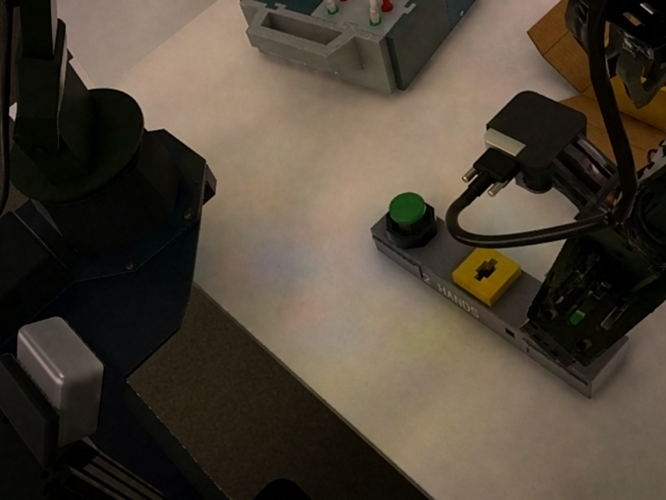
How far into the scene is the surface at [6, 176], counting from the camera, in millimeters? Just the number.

566

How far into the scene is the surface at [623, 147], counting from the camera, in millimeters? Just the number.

281

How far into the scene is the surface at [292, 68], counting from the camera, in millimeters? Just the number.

895

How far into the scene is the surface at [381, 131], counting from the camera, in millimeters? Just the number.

801

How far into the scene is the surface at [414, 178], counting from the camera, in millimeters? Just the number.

754

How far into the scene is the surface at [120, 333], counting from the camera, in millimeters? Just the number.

605

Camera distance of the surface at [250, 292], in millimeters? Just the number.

726

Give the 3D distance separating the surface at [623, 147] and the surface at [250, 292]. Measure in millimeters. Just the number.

491

